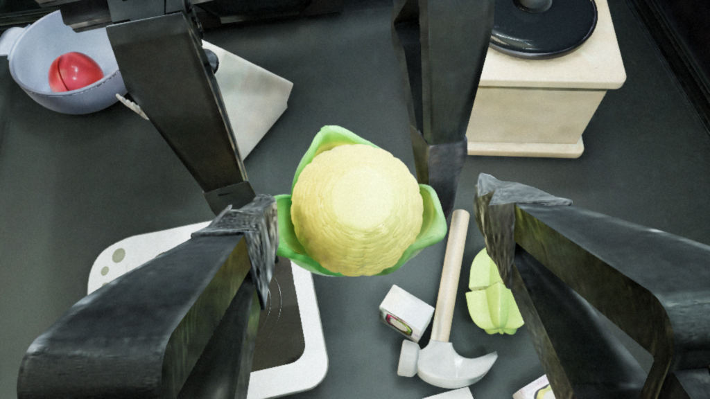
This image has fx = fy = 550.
How wide is the white sushi slice at pixel x=406, y=317, so I know how far to open the claw? (Unit: cm) -> 4.2 centimeters
What's the distance to the toy tomato at pixel x=60, y=87 from the camera position? (Unit: cm) -> 52.9 centimeters
Please tell me the depth of the white sushi slice at pixel x=406, y=317 as seen from the camera. (Unit: cm) -> 42.0 centimeters
